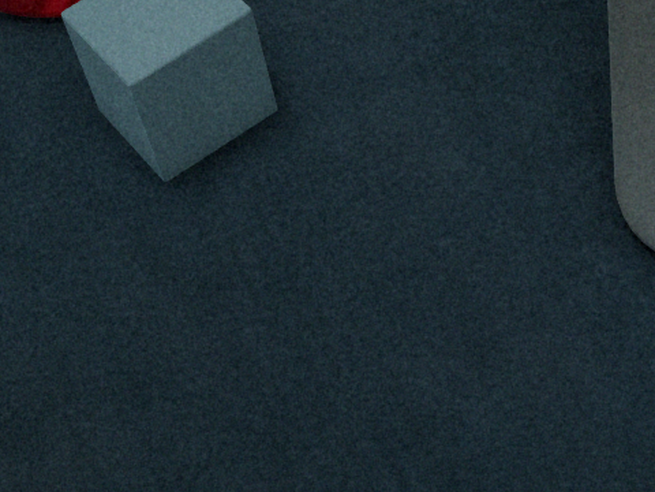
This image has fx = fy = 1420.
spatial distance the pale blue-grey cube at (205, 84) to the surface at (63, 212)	5.1 centimeters
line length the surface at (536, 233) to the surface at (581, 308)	2.3 centimeters
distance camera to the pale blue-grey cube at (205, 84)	34.7 centimeters
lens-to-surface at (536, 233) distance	33.5 centimeters
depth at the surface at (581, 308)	32.1 centimeters
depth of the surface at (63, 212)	36.0 centimeters
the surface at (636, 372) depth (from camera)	30.9 centimeters
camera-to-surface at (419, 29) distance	38.0 centimeters
